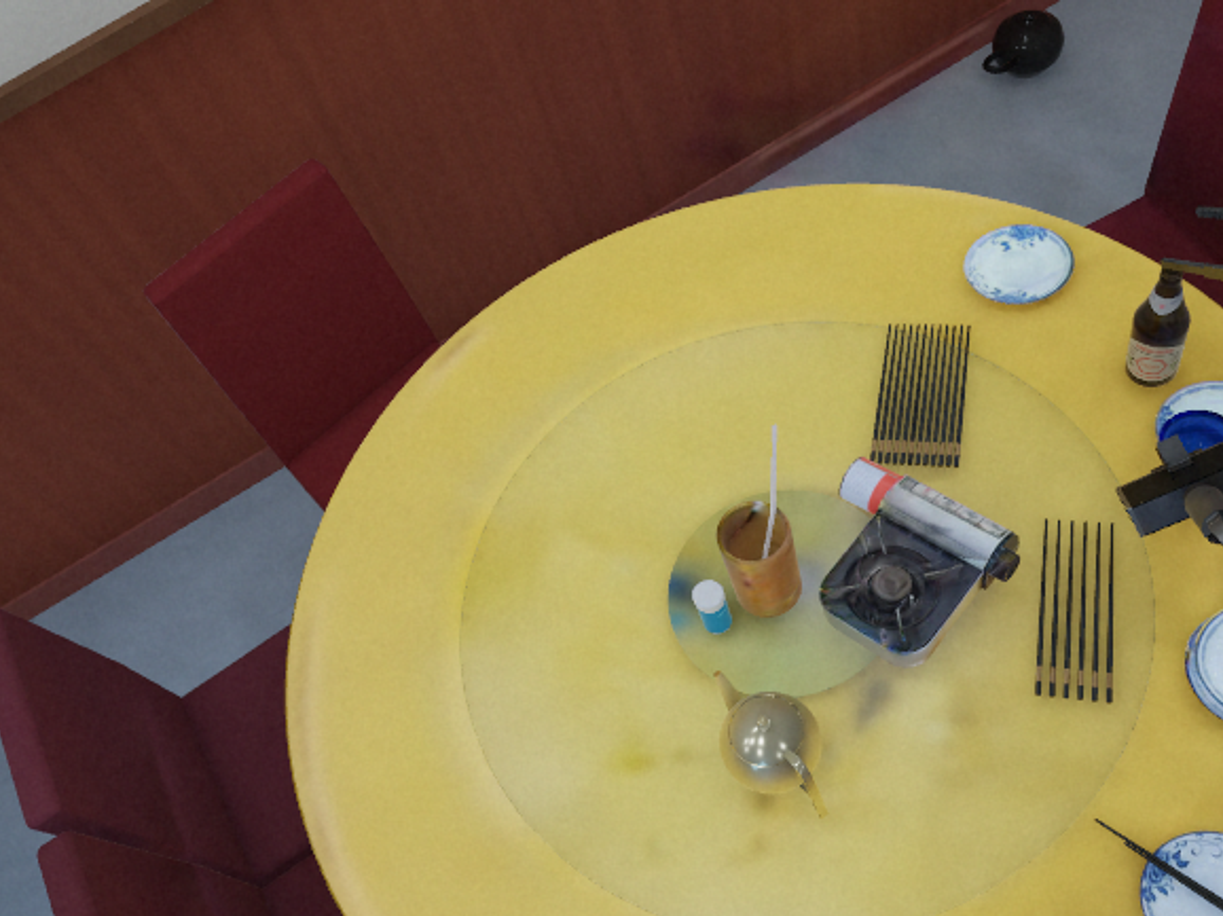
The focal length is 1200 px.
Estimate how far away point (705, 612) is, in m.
1.674
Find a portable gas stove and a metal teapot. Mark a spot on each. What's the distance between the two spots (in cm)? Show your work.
Portable gas stove: pixel (883, 572), depth ≈ 161.9 cm
Metal teapot: pixel (783, 762), depth ≈ 150.5 cm
Gap across the image ≈ 27.8 cm
Depth gap = 161.9 - 150.5 = 11.4 cm
Straight-line distance = sqrt(gap across the image^2 + depth gap^2) = sqrt(27.8^2 + 11.4^2) = 30.0 cm
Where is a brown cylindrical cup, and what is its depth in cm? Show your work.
Location: (769, 578)
Opposite edges: (728, 569), (795, 547)
Apparent span = sqrt((795 - 728)^2 + (569 - 547)^2) = 71 px
True span ≈ 9.6 cm
Depth = focal length * true span / apparent span = 1200 * 9.6 / 71 = 162.3 cm
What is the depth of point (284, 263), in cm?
229.3
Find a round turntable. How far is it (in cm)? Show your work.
Location: (621, 735)
Opposite edges: (459, 630), (1154, 630)
Apparent span = 1154 - 459 = 695 px
True span ≈ 97.2 cm
Depth = focal length * true span / apparent span = 1200 * 97.2 / 695 = 167.8 cm
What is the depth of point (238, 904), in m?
1.931
